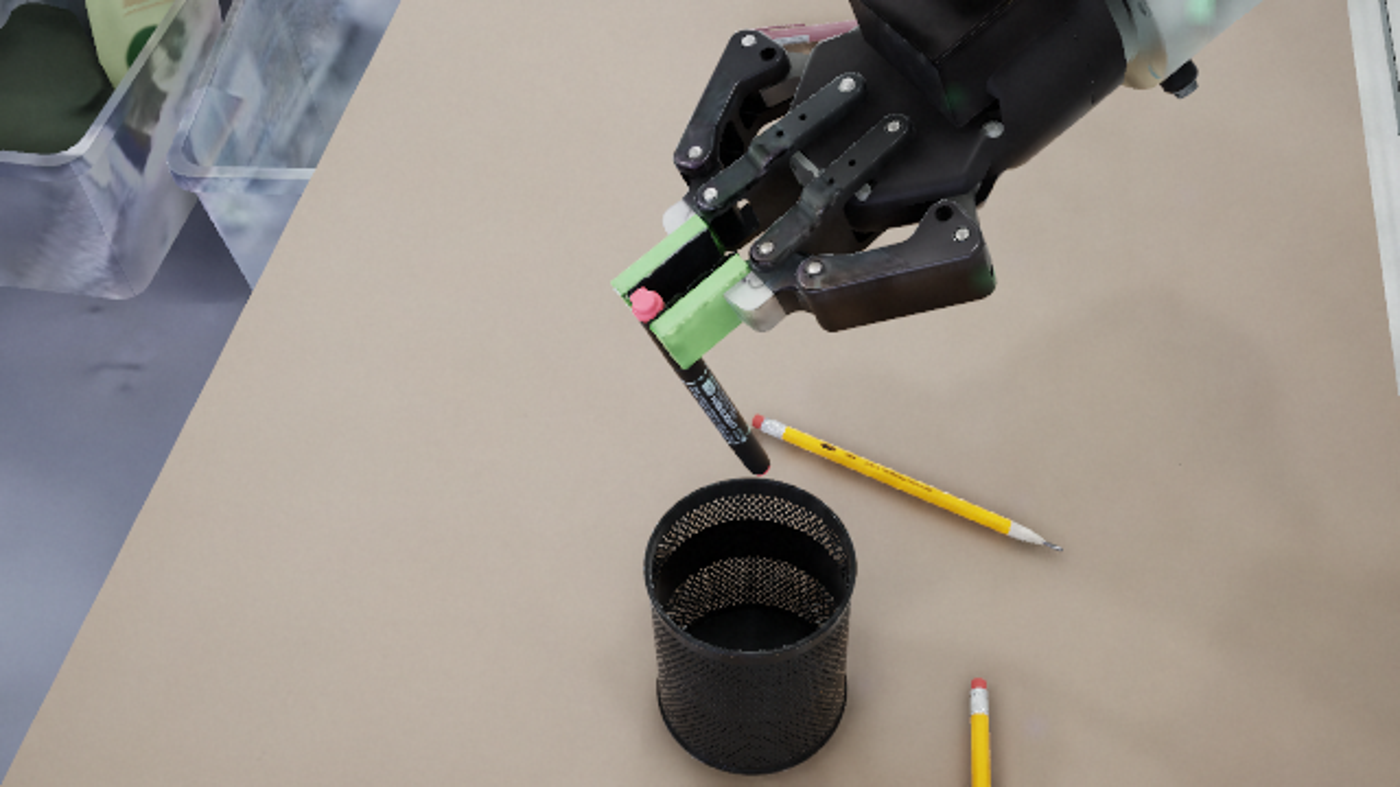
**I need the width of the black mesh pen holder. [inches] No need to be exact. Spell it out.**
three inches

**Whats the length of the black mesh pen holder
[inches] No need to be exact. Spell it out.**
five inches

**Which one is more in the foreground, the yellow pencil at (963, 506) or the black mesh pen holder?**
the black mesh pen holder

**How far away from the viewer does the black pen at (729, 418) sit (inches)? No need to be exact. Spell it out.**
twenty-two inches

